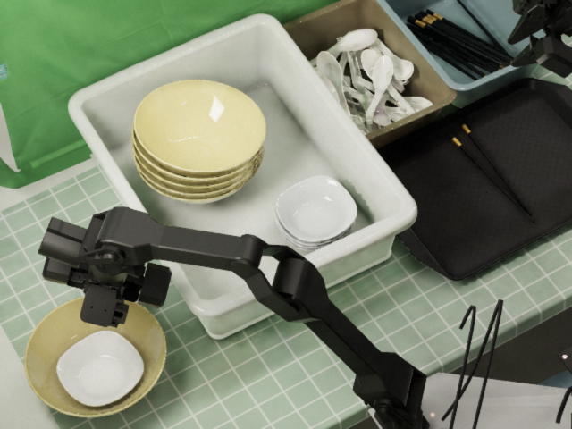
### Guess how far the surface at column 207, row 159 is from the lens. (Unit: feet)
8.8 ft.

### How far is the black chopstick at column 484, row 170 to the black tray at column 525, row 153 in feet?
0.3 ft.

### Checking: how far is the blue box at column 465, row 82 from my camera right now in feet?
9.3 ft.

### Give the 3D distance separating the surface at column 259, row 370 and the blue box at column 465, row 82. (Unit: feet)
2.3 ft.

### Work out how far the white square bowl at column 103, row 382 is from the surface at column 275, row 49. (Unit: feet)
2.2 ft.

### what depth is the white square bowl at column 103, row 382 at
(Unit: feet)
8.2 ft.

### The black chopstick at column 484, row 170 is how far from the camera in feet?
8.9 ft.

